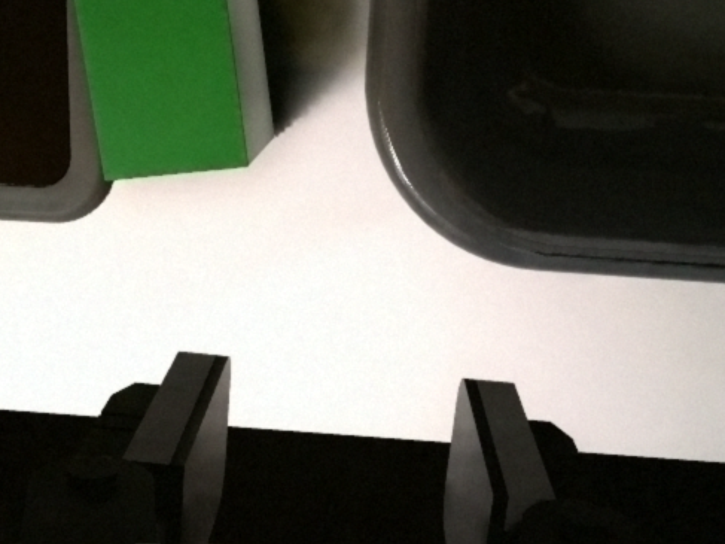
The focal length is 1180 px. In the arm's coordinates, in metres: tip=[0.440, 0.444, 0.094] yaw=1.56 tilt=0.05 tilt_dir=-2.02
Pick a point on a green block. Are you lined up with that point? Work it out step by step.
Green block: at (188, 6)
Where the gripper would land: (373, 266)
Error right in the picture ≈ -0.036 m
Error up in the picture ≈ 0.051 m
Picture right, in the arm's axes = (cos(yaw), sin(yaw)) = (cos(1.56), sin(1.56)) = (0.011, 1.000)
Picture up, in the arm's axes = (-sin(yaw), cos(yaw)) = (-1.000, 0.011)
Move = error right × picture right + error up × picture up = -0.036 × (0.011, 1.000) + 0.051 × (-1.000, 0.011) = (-0.051, -0.035) m
New position = tip + move = (0.440, 0.444) + (-0.051, -0.035) = (0.389, 0.409) m
Length of the move = √((-0.051)² + (-0.035)²) = 0.062 m
Lined up (within 0.02 m)? 0.062 ≥ 0.02, so no
